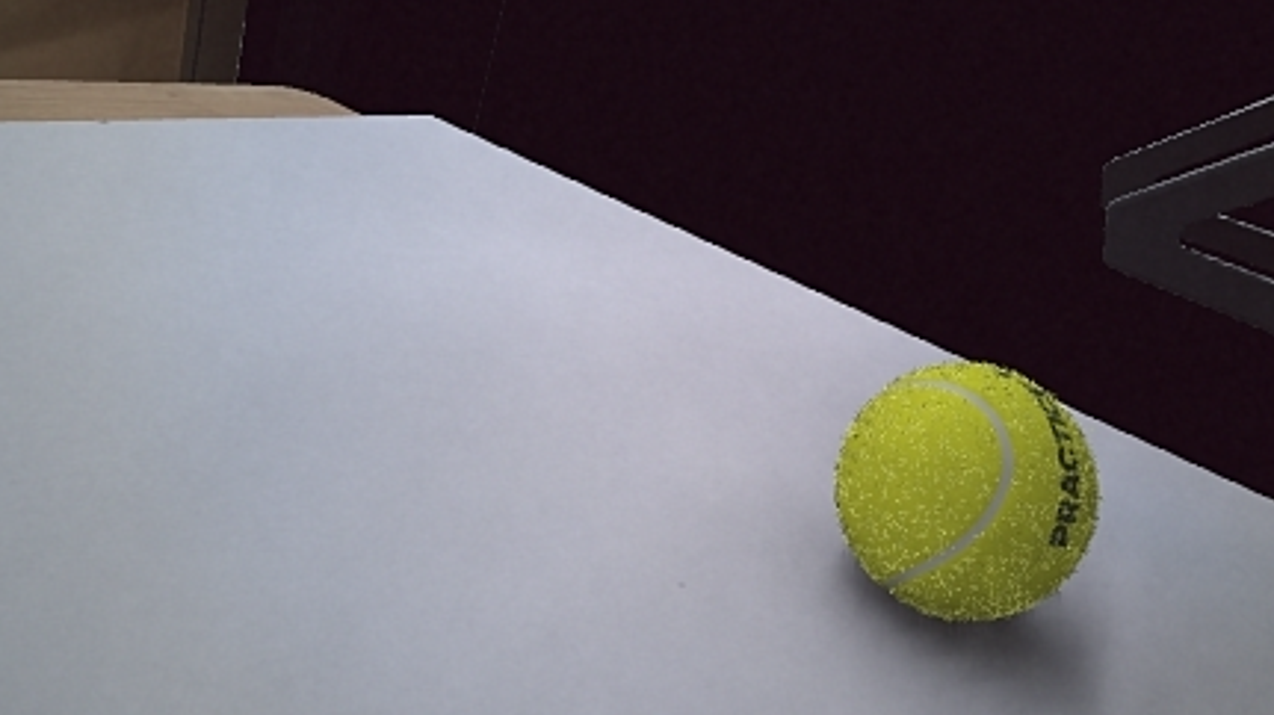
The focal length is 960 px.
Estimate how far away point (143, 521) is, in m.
0.193
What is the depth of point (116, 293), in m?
0.268
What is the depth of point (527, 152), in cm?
147.1
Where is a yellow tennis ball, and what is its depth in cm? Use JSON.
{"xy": [991, 483], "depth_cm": 22.1}
